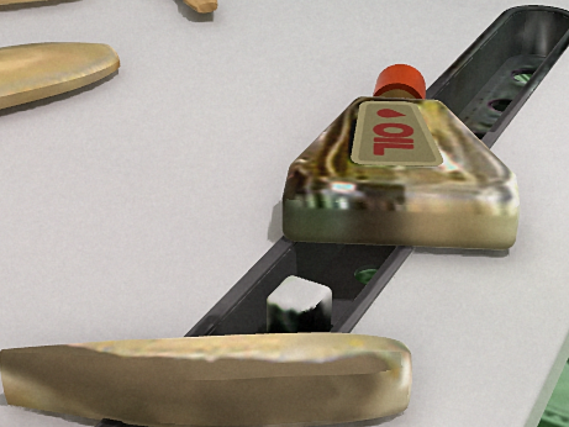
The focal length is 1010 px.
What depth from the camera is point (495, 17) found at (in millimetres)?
287

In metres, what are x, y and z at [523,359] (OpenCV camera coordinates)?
(0.037, 0.023, 0.158)

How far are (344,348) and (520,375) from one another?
1.25 inches

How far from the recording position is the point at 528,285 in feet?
0.576

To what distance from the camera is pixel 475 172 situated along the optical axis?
186 millimetres

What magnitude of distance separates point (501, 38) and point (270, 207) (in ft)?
0.383

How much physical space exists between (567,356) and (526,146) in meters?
0.062

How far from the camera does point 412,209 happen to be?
179mm

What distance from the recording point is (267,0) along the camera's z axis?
29.9 cm

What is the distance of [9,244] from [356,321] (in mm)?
67

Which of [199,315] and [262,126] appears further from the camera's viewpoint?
[262,126]

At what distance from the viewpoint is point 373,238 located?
0.183 m

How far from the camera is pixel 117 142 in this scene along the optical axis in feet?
0.724

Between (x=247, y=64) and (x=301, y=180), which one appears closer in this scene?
(x=301, y=180)

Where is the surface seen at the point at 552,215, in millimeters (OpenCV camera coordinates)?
(52, 0, 195)

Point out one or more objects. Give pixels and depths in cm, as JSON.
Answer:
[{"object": "pale elongated curved chunk", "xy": [261, 379], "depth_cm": 13.8}]

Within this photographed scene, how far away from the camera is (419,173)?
0.186 m

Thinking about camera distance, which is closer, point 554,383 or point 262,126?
point 554,383
